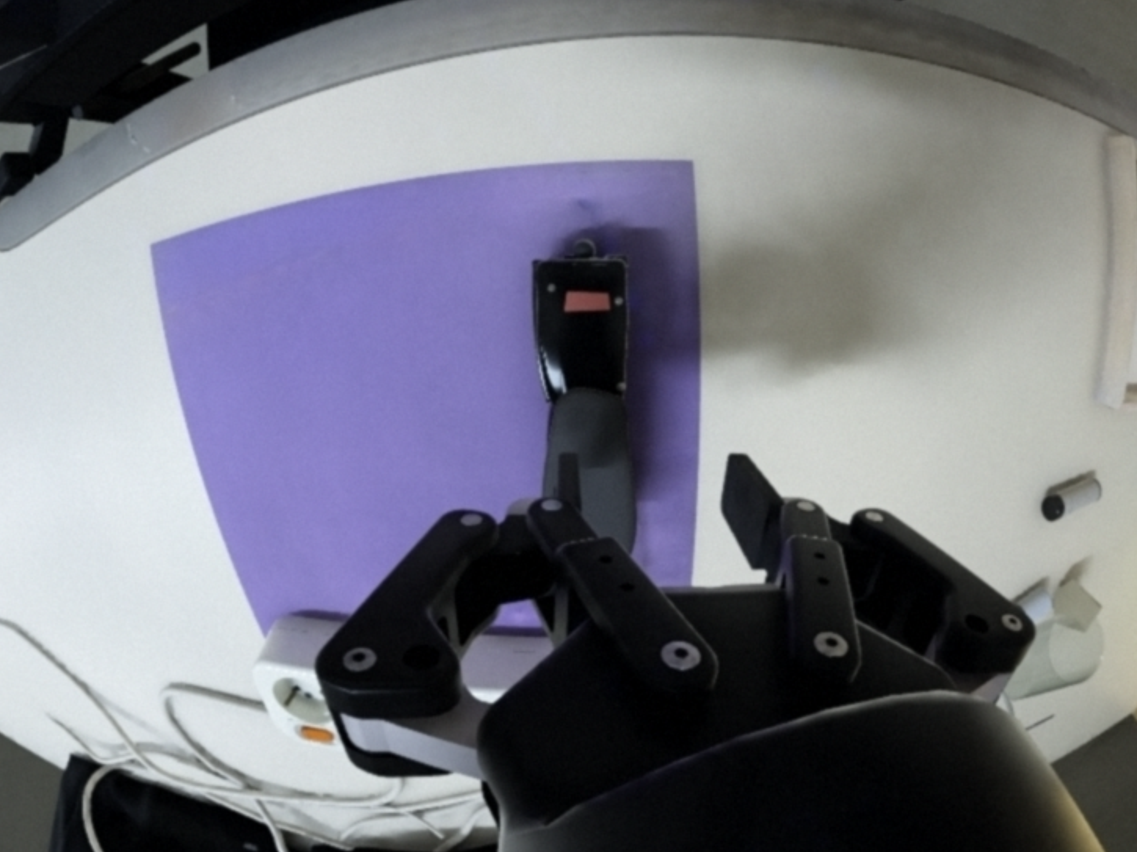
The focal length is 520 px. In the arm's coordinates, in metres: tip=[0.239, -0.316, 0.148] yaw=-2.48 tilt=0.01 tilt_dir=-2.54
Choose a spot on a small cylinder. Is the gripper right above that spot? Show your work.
Small cylinder: at (1057, 509)
Spot straight below the gripper: (627, 416)
Error right in the picture ≈ 0.302 m
Error up in the picture ≈ -0.046 m
Picture right, in the arm's axes = (cos(yaw), sin(yaw)) = (cos(-2.48), sin(-2.48)) = (-0.789, -0.614)
Picture up, in the arm's axes = (-sin(yaw), cos(yaw)) = (0.614, -0.789)
Move = error right · picture right + error up · picture up = 0.302 · (-0.789, -0.614) + (-0.046) · (0.614, -0.789) = (-0.267, -0.149) m
Goal = tip + move = (0.239, -0.316) + (-0.267, -0.149) = (-0.028, -0.465) m
Length of the move = √((-0.267)² + (-0.149)²) = 0.306 m
Lined up (within 0.02 m)? 0.306 ≥ 0.02, so no
